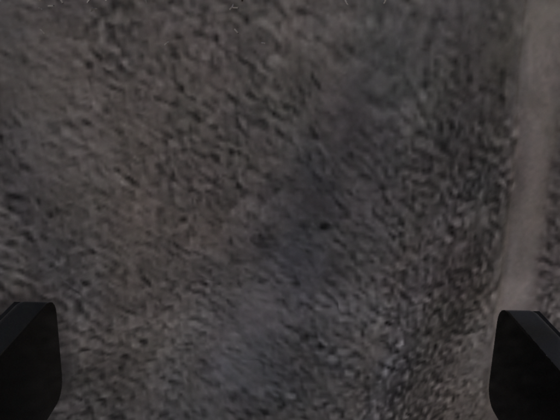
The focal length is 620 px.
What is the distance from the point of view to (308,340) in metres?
0.14

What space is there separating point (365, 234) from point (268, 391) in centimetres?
4.4

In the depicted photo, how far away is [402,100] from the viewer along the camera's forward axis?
0.12 metres

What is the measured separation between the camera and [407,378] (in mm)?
143

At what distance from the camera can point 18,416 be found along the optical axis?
10.7 centimetres

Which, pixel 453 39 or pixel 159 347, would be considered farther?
pixel 159 347

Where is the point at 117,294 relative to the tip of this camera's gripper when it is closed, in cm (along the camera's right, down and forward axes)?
(-3.8, -0.4, 0.6)

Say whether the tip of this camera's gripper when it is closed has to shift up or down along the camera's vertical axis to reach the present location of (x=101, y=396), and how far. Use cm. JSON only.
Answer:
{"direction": "down", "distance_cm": 2.1}

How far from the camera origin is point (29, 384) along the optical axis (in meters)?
0.11

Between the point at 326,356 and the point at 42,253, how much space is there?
67mm

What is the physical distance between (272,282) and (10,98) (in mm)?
68

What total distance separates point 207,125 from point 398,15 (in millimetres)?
46

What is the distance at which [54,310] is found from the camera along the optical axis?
123mm

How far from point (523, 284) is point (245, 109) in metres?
0.08

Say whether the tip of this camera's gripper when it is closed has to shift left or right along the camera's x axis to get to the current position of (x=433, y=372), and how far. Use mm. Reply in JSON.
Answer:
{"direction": "right", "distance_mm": 36}

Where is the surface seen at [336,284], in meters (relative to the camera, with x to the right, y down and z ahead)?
(0.012, 0.016, 0.136)

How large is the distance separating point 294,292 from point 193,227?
27 millimetres

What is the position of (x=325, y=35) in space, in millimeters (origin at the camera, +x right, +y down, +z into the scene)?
(9, -35, 126)

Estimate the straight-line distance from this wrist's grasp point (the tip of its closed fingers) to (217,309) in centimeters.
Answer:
1.6

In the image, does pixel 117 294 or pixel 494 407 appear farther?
pixel 117 294

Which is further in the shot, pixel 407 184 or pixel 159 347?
pixel 159 347

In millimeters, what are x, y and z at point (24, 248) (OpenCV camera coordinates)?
(-56, 8, 137)

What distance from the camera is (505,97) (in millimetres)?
127

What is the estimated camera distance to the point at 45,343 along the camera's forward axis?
0.12 m

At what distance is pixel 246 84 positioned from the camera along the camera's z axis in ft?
0.43
